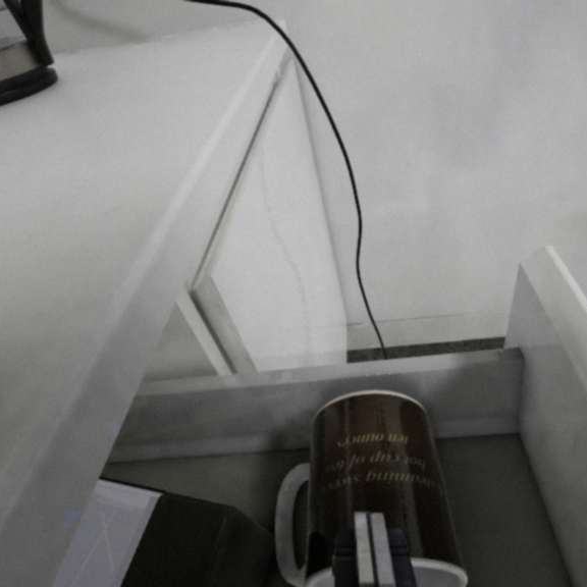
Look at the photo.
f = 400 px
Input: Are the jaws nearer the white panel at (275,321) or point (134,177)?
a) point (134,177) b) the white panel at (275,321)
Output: a)
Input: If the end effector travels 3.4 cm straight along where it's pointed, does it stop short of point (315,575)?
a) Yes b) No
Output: a)
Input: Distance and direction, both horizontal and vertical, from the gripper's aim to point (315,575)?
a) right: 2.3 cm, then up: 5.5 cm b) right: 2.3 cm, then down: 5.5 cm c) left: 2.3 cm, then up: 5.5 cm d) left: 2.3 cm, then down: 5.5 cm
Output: d)
